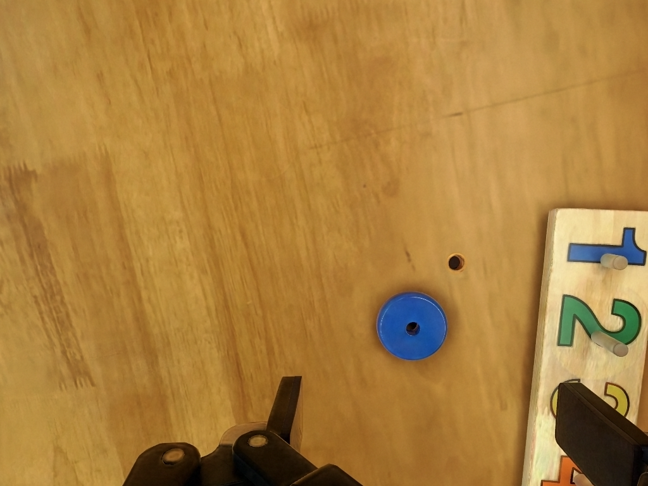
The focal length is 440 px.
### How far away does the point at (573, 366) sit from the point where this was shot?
23.7 centimetres

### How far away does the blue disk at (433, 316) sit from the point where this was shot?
23.8 centimetres

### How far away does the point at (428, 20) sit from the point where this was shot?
23.2 centimetres

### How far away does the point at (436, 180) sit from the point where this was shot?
24.1 centimetres

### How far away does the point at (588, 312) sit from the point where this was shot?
23.3 centimetres

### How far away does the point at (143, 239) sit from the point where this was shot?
25.3 centimetres

